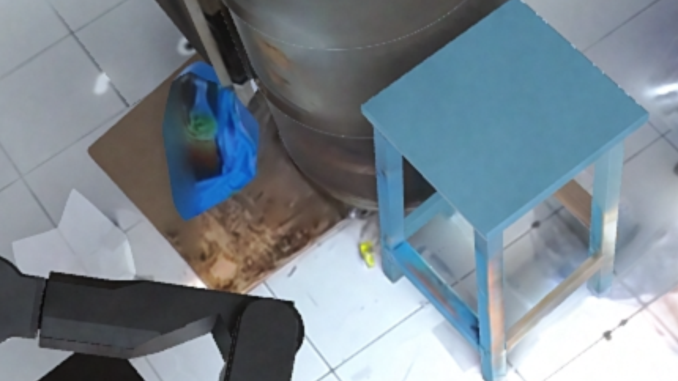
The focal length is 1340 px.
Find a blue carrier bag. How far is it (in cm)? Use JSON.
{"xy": [210, 167], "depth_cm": 305.7}
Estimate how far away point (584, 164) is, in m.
2.316
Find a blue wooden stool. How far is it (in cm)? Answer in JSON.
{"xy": [522, 77], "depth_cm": 241.3}
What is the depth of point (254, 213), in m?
3.043
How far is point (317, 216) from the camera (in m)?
3.016
